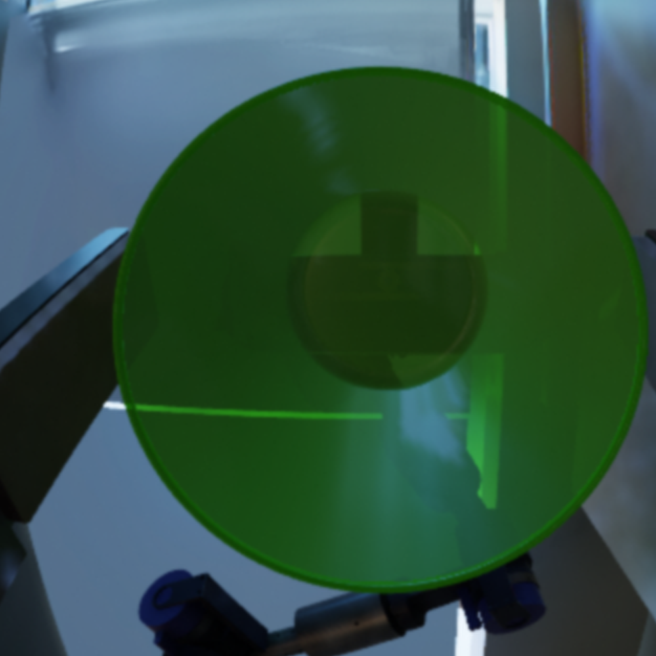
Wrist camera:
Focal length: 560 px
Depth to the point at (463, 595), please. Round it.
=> 60 centimeters
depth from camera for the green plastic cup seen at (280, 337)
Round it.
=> 15 centimeters
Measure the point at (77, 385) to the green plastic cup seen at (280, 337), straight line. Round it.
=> 8 centimeters
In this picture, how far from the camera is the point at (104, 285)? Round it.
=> 8 centimeters
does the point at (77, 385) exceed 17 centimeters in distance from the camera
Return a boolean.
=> false
